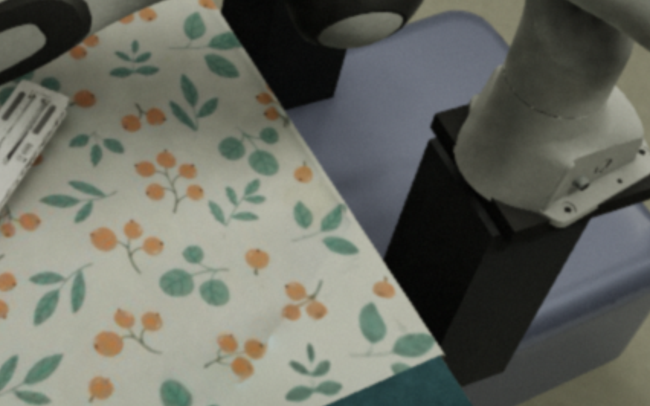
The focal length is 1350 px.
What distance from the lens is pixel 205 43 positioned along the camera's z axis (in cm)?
157.0

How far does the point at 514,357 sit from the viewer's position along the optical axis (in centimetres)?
192.4

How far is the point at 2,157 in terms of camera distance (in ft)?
4.544

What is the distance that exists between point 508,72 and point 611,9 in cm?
20.8

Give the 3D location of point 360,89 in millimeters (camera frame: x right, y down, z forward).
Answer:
(55, -176, 2095)

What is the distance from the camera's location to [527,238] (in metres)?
1.488

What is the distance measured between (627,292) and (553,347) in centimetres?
13.2

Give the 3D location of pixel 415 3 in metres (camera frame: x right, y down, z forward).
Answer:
(0.070, -0.153, 1.043)

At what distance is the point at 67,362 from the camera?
1295 millimetres

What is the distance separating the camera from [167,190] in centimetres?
143.6

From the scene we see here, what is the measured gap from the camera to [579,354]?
6.803 ft

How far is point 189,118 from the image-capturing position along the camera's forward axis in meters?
1.500

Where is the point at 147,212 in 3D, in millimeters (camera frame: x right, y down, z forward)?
(-187, 11, 1414)

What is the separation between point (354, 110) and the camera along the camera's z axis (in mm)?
2067
